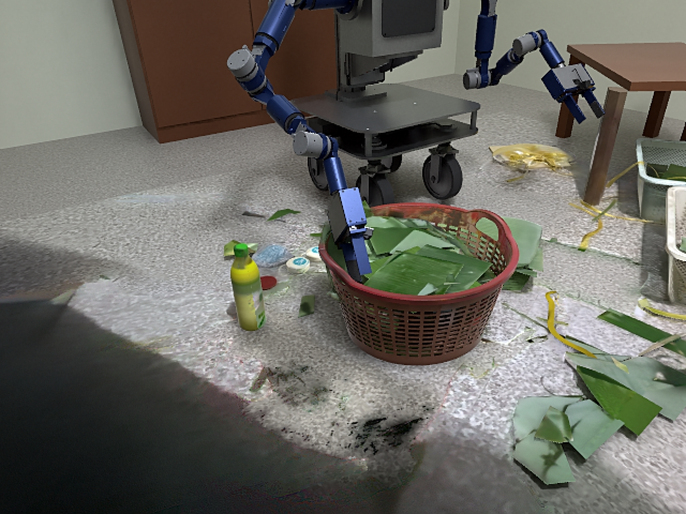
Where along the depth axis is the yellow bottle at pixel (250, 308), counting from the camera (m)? 1.20 metres.
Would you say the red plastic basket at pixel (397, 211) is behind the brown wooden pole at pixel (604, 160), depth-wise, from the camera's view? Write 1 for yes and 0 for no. 0
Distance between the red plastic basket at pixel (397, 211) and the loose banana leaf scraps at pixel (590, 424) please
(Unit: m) 0.68 metres.
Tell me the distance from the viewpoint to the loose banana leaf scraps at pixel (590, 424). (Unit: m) 0.93 metres.
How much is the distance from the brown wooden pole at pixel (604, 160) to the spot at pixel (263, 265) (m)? 1.23 metres.
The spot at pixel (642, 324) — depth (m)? 1.20 metres.
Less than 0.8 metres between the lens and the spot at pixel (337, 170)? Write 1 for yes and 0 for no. 0
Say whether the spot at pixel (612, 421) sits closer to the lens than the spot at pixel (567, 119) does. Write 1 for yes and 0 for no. 1
